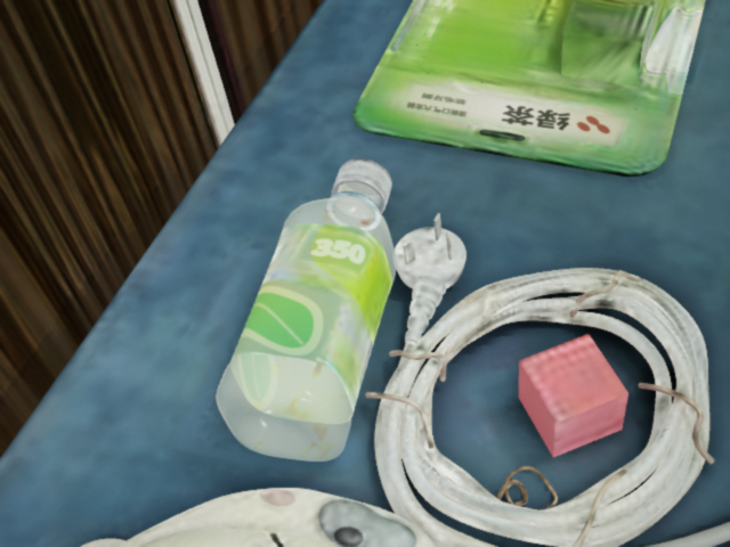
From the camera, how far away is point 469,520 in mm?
402

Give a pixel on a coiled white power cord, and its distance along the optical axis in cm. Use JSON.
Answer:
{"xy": [621, 520], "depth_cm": 39.7}

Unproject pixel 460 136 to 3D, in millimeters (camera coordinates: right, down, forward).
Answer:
(58, -84, 576)

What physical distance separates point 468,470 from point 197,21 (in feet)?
2.31

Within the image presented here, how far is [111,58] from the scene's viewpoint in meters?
0.90

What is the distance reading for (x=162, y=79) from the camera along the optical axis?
0.97 m

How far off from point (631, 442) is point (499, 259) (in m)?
0.13

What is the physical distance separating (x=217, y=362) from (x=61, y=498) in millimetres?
100

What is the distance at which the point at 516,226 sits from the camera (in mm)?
528

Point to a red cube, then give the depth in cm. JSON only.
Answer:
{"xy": [584, 394], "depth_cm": 41.9}

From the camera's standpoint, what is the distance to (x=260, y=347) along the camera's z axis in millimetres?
428

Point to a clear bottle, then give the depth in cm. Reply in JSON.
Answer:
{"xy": [268, 390], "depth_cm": 41.0}

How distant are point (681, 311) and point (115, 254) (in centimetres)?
68.2

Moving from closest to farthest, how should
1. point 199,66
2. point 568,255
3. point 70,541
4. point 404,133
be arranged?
1. point 70,541
2. point 568,255
3. point 404,133
4. point 199,66

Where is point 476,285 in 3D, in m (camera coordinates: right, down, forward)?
(0.059, 0.006, 0.505)

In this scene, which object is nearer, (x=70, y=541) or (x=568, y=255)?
(x=70, y=541)

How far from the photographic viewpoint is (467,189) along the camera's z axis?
0.55 metres

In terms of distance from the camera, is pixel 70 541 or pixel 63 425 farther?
pixel 63 425

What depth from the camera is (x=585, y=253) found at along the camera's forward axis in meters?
0.51

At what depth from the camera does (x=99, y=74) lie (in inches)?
35.20
